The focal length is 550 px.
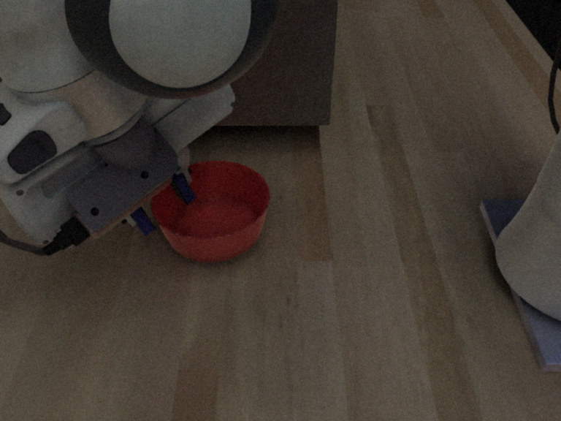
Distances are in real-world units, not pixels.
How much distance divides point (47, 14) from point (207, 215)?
30.7 cm

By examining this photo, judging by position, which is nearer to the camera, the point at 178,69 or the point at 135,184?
the point at 178,69

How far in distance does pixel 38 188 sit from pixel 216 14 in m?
0.219

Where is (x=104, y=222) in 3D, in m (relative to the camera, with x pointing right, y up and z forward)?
(-0.129, -0.009, 0.400)

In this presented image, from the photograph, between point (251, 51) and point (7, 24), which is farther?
point (7, 24)

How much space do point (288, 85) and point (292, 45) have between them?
4.8 centimetres

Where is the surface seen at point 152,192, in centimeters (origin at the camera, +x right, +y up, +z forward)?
(-9.9, 1.4, 42.6)

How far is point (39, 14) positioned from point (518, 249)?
0.414 m

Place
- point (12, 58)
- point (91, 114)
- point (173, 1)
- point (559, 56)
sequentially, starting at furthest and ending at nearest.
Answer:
point (559, 56)
point (91, 114)
point (12, 58)
point (173, 1)

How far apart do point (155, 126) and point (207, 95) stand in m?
0.050

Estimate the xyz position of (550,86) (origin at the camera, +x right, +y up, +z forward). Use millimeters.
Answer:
(280, 128, 570)

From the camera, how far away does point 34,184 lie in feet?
1.261

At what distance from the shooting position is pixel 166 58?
0.251 m

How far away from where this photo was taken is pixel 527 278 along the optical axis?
0.476m

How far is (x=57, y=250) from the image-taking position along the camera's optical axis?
399mm

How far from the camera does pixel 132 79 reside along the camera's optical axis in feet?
0.862

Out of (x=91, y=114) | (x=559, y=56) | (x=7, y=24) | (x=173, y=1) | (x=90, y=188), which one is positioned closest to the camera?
(x=173, y=1)

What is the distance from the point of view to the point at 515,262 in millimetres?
488

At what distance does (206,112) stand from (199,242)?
0.122m

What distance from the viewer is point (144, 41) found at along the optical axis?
0.799 feet

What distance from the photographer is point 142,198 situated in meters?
0.414

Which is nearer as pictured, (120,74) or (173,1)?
(173,1)

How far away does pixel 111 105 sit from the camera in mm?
366
